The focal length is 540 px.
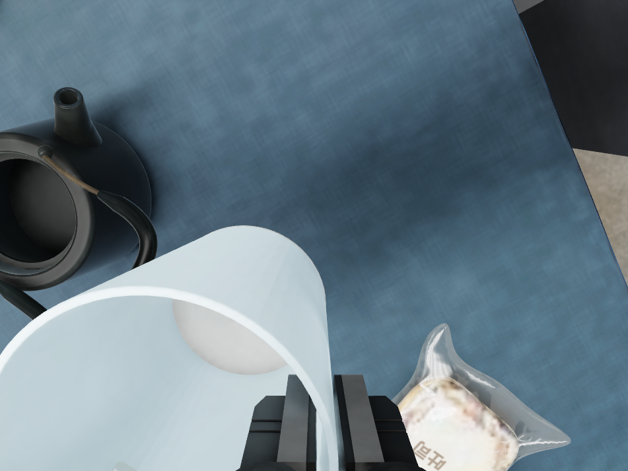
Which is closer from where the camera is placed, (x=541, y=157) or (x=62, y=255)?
(x=62, y=255)

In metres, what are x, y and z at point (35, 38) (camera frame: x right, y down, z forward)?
(-0.159, -0.112, 0.307)

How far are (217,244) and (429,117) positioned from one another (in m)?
0.19

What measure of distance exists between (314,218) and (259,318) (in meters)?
0.22

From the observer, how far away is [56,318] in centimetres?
11.0

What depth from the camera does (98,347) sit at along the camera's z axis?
0.16 m

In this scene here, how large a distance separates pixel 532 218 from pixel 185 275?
0.26m

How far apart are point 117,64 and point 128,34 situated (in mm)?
18

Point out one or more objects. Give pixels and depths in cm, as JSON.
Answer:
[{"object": "black teapot", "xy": [72, 188], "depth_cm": 25.5}]

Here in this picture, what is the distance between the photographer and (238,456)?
6.55 inches

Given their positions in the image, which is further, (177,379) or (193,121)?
(193,121)

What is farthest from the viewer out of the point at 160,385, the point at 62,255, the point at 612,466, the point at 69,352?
the point at 612,466

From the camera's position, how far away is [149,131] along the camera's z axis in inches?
12.42

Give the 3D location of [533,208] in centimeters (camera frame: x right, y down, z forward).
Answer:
(12.9, -1.6, 31.6)

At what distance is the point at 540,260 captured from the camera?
1.058 ft

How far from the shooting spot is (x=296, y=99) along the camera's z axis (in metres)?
0.31

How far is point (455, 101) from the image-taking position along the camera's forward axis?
0.998 feet

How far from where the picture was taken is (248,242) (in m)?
0.17
